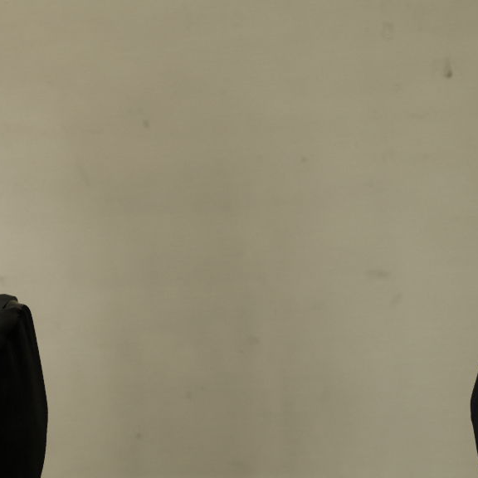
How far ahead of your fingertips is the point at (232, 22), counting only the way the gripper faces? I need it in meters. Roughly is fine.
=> 0.28
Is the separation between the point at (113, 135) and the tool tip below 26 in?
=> Yes.
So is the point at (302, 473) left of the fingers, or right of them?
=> right
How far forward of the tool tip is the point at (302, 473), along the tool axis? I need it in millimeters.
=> 123
